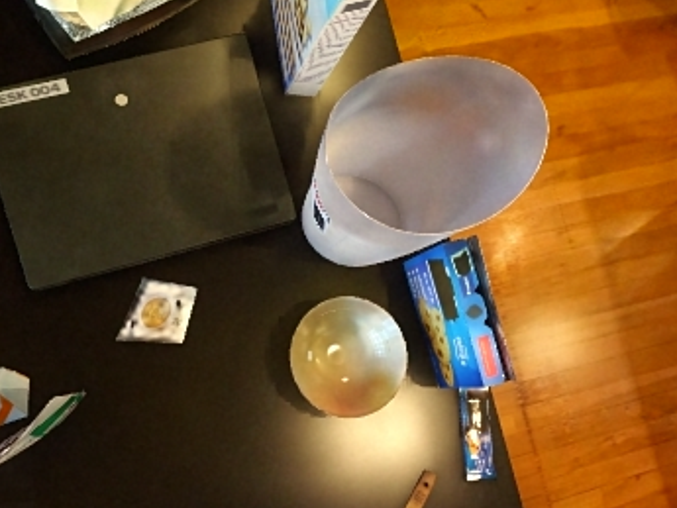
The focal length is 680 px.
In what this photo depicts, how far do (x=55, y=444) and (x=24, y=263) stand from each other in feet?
0.794

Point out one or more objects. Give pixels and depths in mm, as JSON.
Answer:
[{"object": "small white packet", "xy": [165, 320], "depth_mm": 930}, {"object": "wooden spoon", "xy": [420, 489], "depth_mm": 975}, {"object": "black laptop", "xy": [205, 112], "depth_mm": 982}]

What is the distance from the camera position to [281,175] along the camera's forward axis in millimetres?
995

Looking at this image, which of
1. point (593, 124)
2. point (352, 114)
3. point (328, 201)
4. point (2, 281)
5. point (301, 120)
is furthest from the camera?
point (593, 124)

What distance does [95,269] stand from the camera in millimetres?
898

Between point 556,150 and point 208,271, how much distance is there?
4.602 feet

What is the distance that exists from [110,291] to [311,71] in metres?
0.416

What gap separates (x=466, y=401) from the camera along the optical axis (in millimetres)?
1011

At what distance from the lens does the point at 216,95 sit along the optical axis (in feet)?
3.256

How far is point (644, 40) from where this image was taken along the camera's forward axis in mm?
2221

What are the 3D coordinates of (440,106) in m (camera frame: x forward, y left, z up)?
(0.868, -0.124, 0.181)

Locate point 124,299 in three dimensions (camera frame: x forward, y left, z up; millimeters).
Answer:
(924, 297, -63)

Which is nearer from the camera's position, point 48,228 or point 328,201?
point 328,201

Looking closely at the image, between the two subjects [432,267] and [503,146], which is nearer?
[503,146]

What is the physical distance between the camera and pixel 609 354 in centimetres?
197.6

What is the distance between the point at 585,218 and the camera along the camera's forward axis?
80.37 inches

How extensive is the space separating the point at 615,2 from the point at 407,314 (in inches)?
64.73

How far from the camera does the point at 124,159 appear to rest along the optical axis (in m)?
0.938
